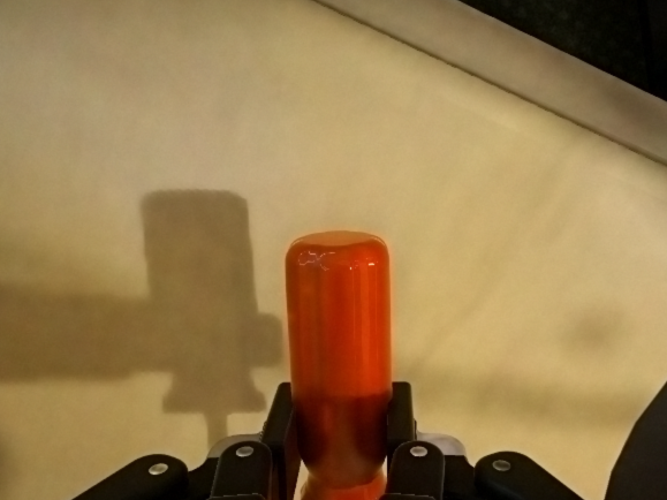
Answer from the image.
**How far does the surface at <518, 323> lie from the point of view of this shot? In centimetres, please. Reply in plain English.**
The camera sees the surface at <518, 323> at a depth of 23.3 centimetres.

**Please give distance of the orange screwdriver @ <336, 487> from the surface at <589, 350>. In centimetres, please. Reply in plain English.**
The straight-line distance between the orange screwdriver @ <336, 487> and the surface at <589, 350> is 12.1 centimetres.

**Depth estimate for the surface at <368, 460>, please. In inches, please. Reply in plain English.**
The estimated depth of the surface at <368, 460> from the camera is 6.6 inches.

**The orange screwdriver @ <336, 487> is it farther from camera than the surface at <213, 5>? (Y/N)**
N.

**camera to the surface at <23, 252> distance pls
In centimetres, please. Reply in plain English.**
The surface at <23, 252> has a depth from the camera of 23.8 centimetres.

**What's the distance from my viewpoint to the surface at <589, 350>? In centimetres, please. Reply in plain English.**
The range from the camera to the surface at <589, 350> is 23.4 centimetres.

